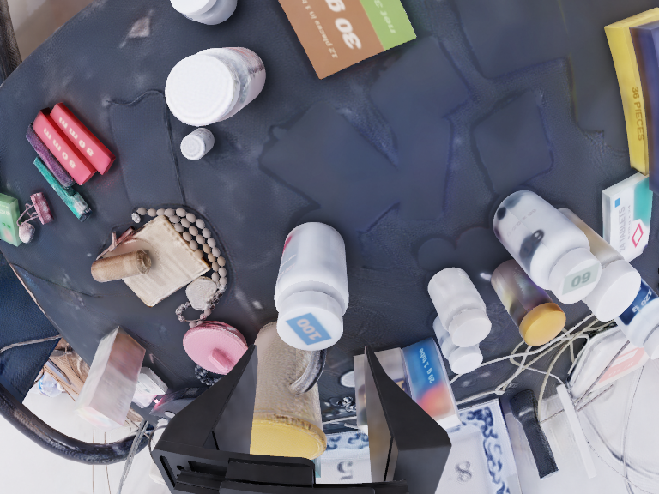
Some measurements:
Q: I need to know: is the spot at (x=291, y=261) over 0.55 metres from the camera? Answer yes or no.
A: No
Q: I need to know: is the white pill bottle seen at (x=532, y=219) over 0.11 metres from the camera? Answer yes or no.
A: Yes
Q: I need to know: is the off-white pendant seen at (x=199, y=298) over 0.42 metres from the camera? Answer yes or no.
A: No
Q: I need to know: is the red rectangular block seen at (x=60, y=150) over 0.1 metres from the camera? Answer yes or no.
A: Yes
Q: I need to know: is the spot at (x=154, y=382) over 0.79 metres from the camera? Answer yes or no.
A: No
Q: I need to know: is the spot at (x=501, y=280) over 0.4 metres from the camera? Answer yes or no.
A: No
